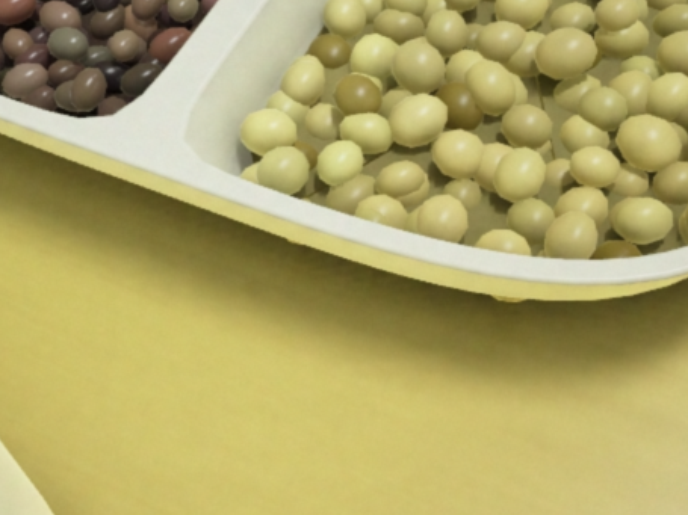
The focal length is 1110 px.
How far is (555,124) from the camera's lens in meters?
0.150

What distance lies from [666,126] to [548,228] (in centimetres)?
2.0

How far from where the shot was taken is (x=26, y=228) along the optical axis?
0.156 meters

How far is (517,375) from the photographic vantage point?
5.39 inches

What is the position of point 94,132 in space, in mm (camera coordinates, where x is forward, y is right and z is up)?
(139, -31, 16)

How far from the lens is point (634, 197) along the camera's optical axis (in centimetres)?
14.2

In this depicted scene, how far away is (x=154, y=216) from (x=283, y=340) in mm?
28

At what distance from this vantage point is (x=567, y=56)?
0.485 ft

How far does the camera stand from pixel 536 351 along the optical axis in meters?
0.139

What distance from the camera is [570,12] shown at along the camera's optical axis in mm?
159

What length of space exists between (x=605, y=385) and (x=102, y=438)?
0.062 m

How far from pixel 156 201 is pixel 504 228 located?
50 millimetres

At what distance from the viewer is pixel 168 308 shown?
0.480 feet

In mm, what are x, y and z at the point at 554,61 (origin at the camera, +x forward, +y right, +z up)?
(148, 28, 26)

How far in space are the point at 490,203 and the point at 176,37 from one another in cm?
4.9

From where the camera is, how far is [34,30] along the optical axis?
0.528ft

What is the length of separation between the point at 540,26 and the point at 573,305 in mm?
43

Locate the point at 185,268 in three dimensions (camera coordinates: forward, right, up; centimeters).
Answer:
(15.0, -2.2, -0.1)
